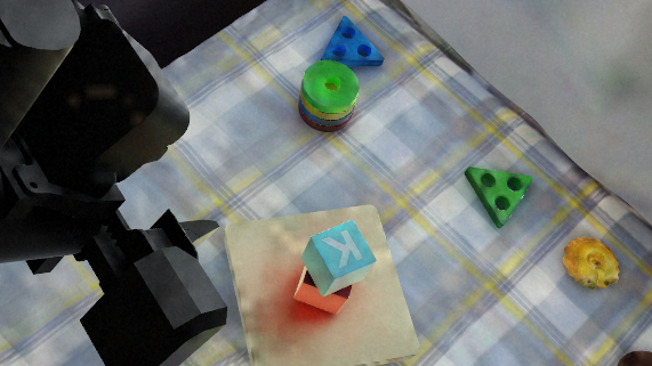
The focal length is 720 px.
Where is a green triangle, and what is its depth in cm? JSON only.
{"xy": [492, 176], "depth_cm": 56.9}
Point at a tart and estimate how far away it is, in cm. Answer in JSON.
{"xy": [586, 255], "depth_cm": 55.1}
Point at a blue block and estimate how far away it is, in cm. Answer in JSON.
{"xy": [328, 255], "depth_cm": 41.0}
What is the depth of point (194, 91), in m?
0.575
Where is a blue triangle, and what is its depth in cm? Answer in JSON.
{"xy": [347, 25], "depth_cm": 61.1}
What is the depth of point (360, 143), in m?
0.575
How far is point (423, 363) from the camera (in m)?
0.508
